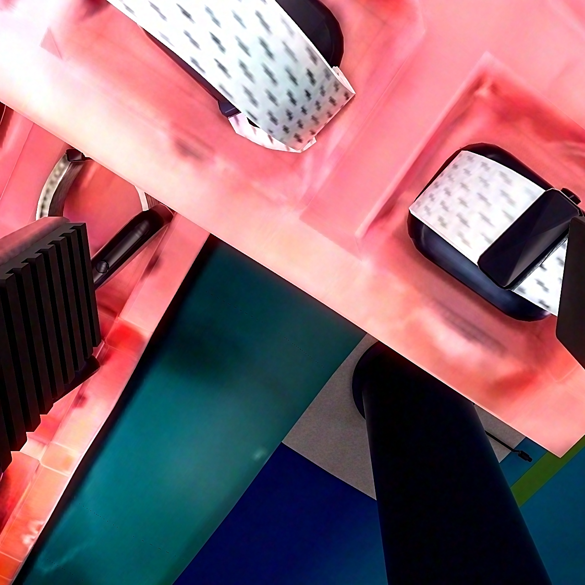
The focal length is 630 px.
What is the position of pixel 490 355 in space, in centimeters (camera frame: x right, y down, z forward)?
(5.6, 1.8, 18.0)

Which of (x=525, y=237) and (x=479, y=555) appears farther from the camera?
(x=479, y=555)

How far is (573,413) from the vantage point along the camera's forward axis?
0.187 m

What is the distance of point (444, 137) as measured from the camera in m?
0.172

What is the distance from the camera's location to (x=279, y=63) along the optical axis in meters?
0.129

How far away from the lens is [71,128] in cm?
16.0

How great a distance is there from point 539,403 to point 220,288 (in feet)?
0.688

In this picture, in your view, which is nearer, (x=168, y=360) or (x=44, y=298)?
(x=44, y=298)

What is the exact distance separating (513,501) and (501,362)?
67.7 cm

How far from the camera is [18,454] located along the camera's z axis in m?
0.384

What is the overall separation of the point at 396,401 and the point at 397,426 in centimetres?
6.2

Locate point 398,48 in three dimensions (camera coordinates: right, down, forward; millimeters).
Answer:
(26, -59, 152)

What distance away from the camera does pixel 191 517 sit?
1.375 ft

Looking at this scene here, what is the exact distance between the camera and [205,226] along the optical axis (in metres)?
0.168

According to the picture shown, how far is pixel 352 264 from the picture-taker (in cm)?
17.1

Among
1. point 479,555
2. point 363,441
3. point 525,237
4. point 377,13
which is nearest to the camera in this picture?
point 525,237

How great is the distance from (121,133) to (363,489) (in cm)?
118.7
